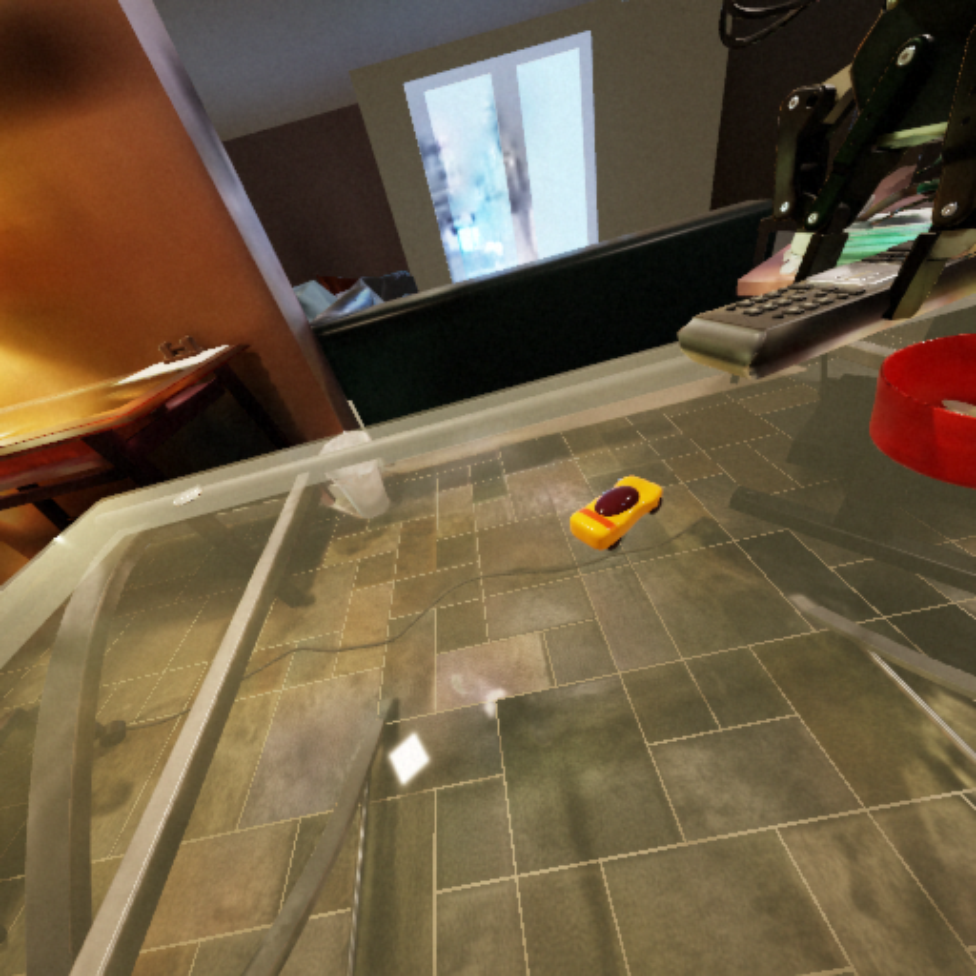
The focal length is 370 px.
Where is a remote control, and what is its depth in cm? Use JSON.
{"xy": [795, 315], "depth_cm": 17.3}
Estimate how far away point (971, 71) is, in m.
0.142
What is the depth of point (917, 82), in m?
0.158
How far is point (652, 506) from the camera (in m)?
0.242
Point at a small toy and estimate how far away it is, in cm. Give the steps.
Pixel: (607, 523)
Opposite edges: (602, 494), (630, 527)
Span in the image = sqrt((630 - 602)**2 + (527 - 494)**2) = 43 px
Physical span ~ 2.7 cm
Depth = focal length * physical span / span in the image = 370 * 2.7 / 43 = 23.2 cm
